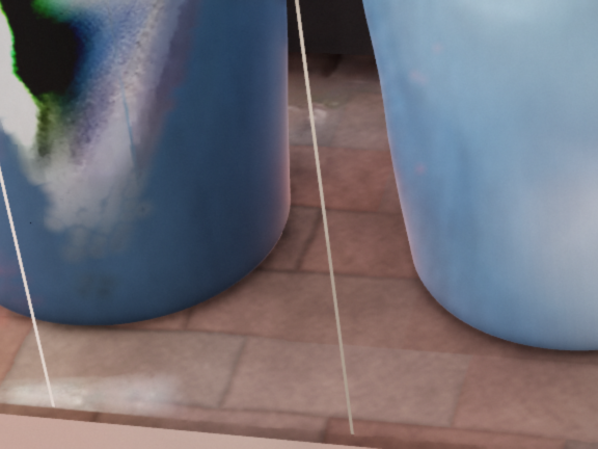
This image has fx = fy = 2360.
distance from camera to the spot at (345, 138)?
2.63 m.

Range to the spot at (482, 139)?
2.15 m.

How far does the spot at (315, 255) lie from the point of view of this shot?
2.47 m.

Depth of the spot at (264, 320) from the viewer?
2.39 m.

